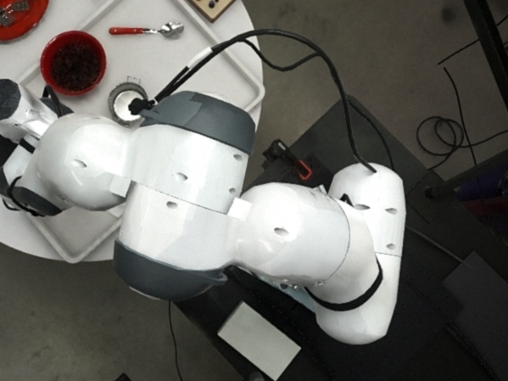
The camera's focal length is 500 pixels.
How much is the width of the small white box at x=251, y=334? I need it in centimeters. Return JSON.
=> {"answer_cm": 8.7}
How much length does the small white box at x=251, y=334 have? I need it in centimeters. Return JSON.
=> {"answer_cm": 15.4}
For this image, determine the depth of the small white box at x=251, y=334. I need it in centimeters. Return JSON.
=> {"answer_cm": 103.8}
